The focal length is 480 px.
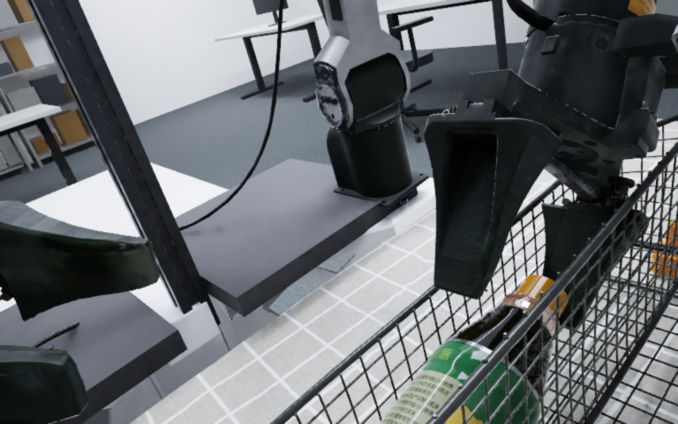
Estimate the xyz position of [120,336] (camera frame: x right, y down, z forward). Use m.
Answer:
(-0.198, 0.113, 0.440)

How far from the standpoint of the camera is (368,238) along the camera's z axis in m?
0.547

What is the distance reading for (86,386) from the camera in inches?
15.25

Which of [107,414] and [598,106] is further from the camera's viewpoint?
[107,414]

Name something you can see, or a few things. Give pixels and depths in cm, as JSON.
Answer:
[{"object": "black wire rack", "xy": [556, 288], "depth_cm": 17.6}]

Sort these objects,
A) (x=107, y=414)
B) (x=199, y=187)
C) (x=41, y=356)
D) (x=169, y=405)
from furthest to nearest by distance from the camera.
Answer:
(x=199, y=187), (x=107, y=414), (x=169, y=405), (x=41, y=356)

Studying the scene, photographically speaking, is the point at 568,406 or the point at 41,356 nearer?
the point at 41,356

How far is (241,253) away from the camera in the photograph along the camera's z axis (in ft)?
1.711

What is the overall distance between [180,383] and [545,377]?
1.492 feet

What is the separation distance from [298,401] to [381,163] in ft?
1.209

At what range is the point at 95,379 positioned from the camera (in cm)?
39.3

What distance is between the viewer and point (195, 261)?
1.743ft

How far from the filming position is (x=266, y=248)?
51.7 centimetres

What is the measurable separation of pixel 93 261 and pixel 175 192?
0.646m

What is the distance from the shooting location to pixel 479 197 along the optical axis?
0.204 meters

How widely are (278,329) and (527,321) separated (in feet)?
1.034

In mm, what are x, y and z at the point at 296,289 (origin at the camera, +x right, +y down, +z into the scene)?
(-166, 300, 1881)

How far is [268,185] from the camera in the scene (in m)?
0.688
